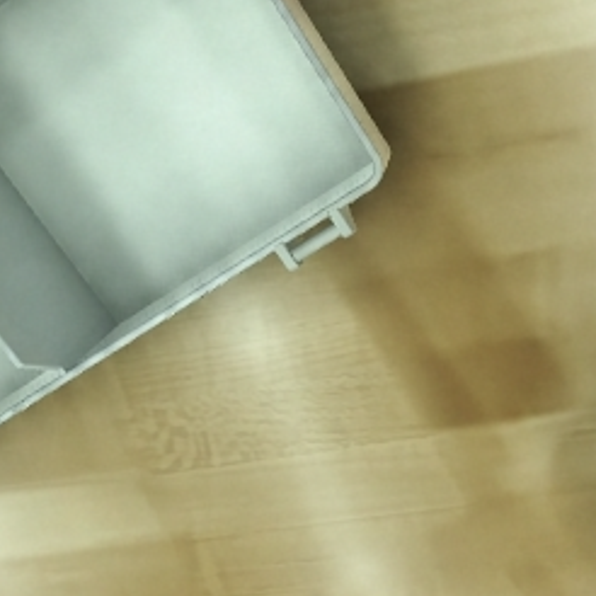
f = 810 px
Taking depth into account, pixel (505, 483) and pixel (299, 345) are 0.081 metres apart.
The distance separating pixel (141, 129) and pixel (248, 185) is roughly 0.034 metres.
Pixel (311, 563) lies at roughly 0.280 metres from the camera.
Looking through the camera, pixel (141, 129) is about 0.249 metres away.
